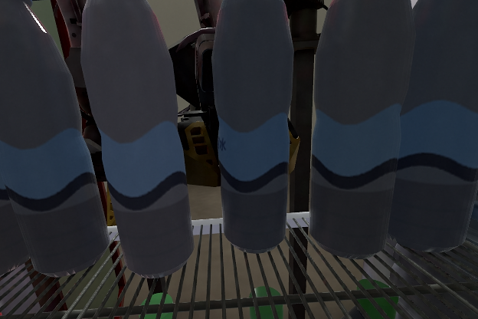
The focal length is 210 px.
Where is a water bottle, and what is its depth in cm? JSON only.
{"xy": [243, 140], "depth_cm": 14.3}
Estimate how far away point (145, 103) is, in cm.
12.4
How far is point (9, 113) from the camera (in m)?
0.130
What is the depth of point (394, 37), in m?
0.118
